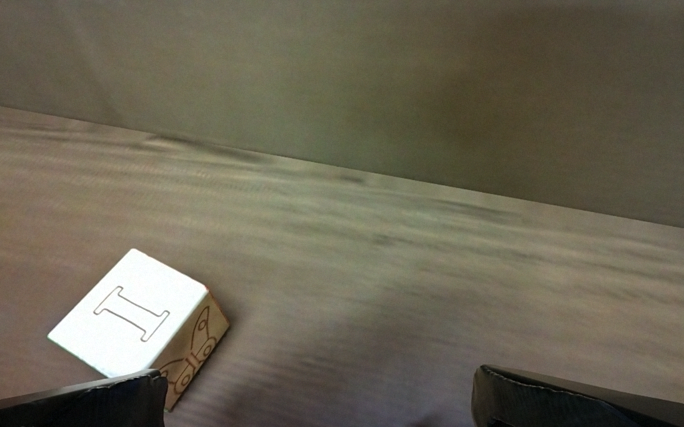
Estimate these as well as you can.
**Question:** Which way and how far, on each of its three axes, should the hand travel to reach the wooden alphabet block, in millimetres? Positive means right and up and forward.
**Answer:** [-44, 8, 21]

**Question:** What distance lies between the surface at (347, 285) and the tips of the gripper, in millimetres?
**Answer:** 62

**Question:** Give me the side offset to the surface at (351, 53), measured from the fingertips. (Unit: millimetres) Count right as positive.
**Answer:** 8

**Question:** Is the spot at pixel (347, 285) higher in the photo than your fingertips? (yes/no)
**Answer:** Yes

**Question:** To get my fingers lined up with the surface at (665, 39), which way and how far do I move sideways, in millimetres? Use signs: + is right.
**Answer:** 97

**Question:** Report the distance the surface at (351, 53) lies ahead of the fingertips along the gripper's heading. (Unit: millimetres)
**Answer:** 64

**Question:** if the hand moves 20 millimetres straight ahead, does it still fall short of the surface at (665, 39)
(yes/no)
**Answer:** Yes

